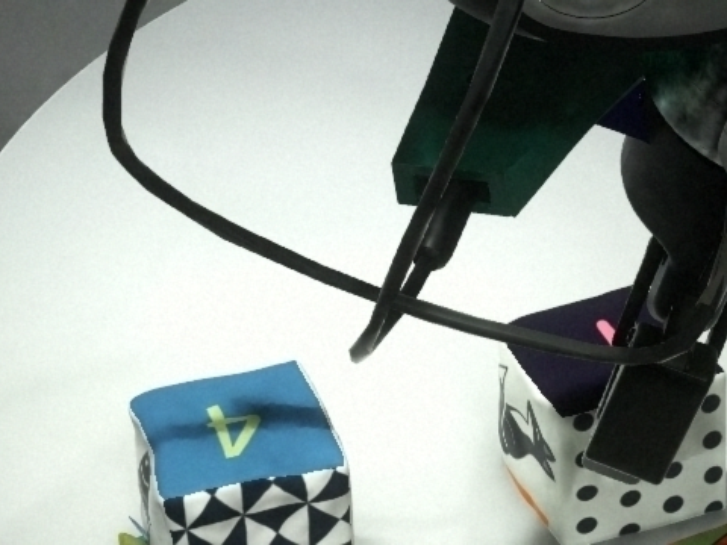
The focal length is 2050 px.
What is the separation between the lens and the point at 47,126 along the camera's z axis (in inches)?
48.18

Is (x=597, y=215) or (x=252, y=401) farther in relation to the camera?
(x=597, y=215)

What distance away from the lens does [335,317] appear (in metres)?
1.049

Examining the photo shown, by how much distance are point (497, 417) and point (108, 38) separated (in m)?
0.886

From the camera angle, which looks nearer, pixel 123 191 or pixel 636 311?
pixel 636 311

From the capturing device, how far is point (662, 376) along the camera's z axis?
63.1 centimetres

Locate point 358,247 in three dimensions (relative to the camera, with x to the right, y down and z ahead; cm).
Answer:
(-0.3, -1.3, 110.2)

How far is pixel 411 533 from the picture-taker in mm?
909

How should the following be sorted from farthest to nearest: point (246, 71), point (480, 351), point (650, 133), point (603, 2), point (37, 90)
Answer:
point (37, 90) > point (246, 71) > point (480, 351) > point (650, 133) > point (603, 2)

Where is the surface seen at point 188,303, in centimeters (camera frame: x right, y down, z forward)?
(-9.1, 1.6, 106.4)

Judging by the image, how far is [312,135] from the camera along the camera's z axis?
1203 mm

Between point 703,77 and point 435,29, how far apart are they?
2.442 feet

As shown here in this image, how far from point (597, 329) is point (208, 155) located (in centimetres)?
36.2

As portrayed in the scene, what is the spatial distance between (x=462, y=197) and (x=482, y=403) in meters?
0.414

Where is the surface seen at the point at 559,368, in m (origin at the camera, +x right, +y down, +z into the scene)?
(0.084, 0.041, 0.878)

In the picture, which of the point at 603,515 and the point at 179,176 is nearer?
the point at 603,515

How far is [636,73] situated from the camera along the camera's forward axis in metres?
0.611

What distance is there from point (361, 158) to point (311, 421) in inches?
14.20

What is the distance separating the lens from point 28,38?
5.703 feet

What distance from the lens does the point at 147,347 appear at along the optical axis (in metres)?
1.033

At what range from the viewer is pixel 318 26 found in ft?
4.327

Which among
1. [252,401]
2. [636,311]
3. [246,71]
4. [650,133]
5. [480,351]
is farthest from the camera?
[246,71]

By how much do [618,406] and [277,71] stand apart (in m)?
0.659
